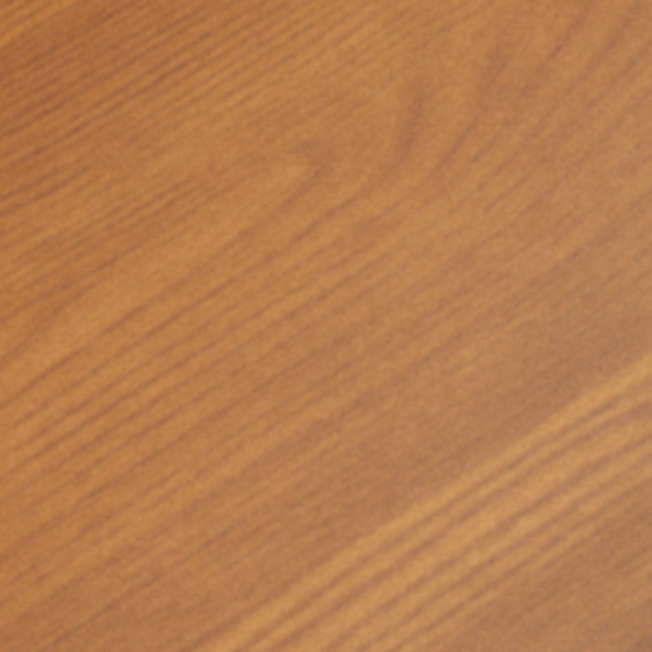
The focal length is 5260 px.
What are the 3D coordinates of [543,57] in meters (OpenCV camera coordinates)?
(0.060, -0.075, 1.456)

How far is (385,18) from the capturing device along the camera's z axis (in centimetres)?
147.5

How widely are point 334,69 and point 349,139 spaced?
0.092 feet

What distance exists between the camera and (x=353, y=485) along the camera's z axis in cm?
136.3

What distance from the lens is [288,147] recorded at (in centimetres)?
144.6

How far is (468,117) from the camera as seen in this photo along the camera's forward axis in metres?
1.445

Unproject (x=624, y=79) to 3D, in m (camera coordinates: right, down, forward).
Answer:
(0.082, -0.068, 1.446)

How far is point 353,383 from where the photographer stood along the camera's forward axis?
138.6 centimetres

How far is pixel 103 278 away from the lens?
142.3 cm

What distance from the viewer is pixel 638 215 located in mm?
1412

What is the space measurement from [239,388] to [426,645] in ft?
0.340

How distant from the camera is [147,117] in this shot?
1.461 m

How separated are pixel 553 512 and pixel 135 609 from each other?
0.110m

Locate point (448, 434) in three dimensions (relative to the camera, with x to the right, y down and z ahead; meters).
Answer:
(0.032, 0.028, 1.370)

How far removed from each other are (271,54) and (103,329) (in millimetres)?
107

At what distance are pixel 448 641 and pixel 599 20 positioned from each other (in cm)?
21.9

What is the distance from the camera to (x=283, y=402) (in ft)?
4.544
